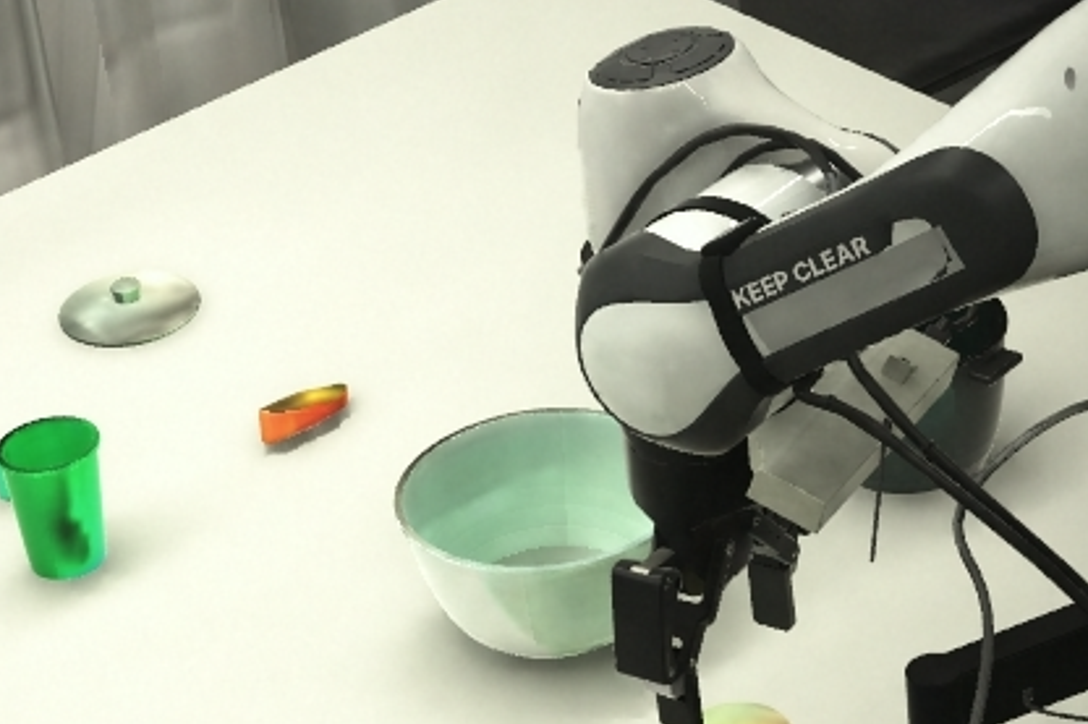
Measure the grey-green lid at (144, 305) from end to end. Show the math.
Actual size ≈ 8.9 cm
Opposite edges: (60, 322), (198, 295)
Size in pixels = sqrt((198 - 60)^2 + (322 - 295)^2) = 141 px
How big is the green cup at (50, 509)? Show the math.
Actual size ≈ 9.3 cm
Opposite edges: (46, 418), (54, 579)
Size in pixels = sqrt((54 - 46)^2 + (579 - 418)^2) = 161 px
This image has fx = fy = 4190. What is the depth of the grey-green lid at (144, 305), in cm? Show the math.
Distance = focal length * actual size / size in pixels = 4190 * 8.9 / 141 = 264.5 cm
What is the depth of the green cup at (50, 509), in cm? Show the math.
Distance = focal length * actual size / size in pixels = 4190 * 9.3 / 161 = 242.0 cm
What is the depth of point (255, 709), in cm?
229.0
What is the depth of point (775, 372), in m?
1.750
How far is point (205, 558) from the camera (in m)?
2.422
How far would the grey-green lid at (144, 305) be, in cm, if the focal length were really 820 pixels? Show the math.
Distance = focal length * actual size / size in pixels = 820 * 8.9 / 141 = 51.8 cm
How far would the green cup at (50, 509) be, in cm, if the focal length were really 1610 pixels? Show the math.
Distance = focal length * actual size / size in pixels = 1610 * 9.3 / 161 = 93.0 cm
